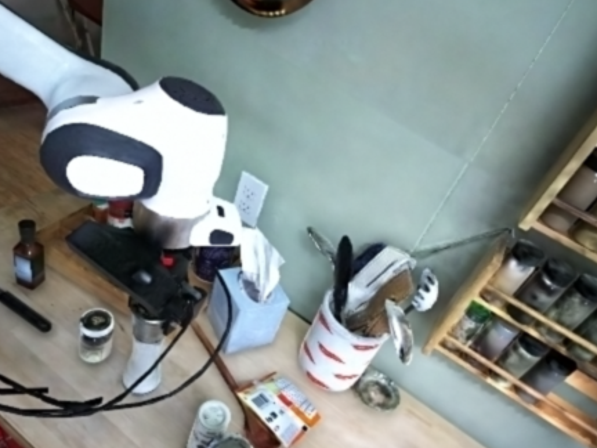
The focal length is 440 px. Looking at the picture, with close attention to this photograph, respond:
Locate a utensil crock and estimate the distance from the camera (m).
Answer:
(325, 344), 0.826 m

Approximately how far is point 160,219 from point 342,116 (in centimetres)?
42.1

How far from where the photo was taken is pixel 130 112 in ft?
1.373

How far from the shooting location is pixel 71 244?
482 mm

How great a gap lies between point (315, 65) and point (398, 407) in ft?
2.253

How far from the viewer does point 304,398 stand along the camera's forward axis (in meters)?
0.818

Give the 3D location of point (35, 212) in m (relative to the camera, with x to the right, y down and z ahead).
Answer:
(-0.606, -0.027, 1.016)

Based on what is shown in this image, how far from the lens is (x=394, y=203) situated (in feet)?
2.637

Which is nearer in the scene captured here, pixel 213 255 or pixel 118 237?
pixel 118 237

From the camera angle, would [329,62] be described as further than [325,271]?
No

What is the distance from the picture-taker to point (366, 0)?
69.5 centimetres

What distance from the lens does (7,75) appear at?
18.03 inches

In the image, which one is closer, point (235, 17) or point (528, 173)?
point (528, 173)

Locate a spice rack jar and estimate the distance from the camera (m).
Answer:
(553, 273), 0.642 m

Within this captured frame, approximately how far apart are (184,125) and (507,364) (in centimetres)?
64.5

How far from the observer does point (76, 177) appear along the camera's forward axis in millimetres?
416

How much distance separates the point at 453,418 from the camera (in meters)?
0.919

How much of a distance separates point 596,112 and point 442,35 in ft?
0.760

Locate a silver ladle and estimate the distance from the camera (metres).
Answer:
[401,325], 0.665 metres

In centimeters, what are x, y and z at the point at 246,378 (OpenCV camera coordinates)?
(-10.0, 29.8, 84.8)
